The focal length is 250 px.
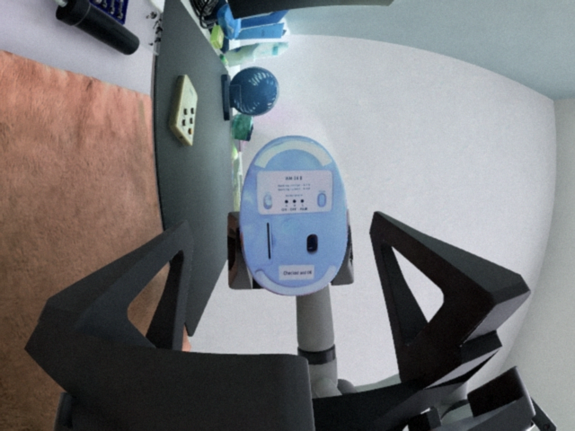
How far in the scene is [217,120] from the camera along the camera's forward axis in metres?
0.47

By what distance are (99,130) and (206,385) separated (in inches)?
6.55

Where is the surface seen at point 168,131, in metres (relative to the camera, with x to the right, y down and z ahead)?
(-0.132, -0.093, 0.244)

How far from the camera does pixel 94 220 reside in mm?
126

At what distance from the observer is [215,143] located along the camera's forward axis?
1.475 feet

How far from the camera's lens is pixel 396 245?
9.2cm

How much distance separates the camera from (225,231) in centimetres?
53.3

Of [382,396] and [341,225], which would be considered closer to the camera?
[382,396]

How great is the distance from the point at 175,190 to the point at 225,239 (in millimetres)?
263

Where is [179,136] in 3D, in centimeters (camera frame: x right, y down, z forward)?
(-12.6, -9.2, 26.1)

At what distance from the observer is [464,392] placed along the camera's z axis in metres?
0.34

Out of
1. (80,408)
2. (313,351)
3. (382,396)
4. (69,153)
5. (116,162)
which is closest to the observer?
(80,408)

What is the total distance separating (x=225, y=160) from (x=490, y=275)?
1.781ft

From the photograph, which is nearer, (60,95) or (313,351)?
(60,95)

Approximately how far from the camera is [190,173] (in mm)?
318

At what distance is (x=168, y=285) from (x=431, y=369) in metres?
0.11

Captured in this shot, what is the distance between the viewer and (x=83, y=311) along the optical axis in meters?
0.04
